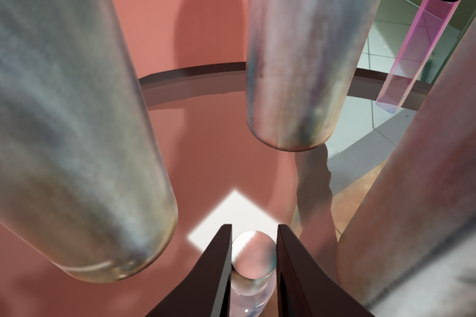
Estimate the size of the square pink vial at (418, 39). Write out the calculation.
Physical size: about 8.7 cm
Edge pixels: (381, 108), (441, 0)
Apparent size = sqrt((441 - 381)^2 + (108 - 0)^2) = 124 px
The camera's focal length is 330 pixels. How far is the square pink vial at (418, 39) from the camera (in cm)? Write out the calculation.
Distance = focal length * physical size / apparent size = 330 * 8.7 / 124 = 23.2 cm
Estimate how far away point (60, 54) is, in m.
0.075
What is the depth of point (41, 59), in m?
0.072
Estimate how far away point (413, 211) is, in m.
0.098
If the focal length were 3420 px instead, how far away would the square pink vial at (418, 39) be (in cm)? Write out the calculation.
Distance = focal length * physical size / apparent size = 3420 * 8.7 / 124 = 240.0 cm
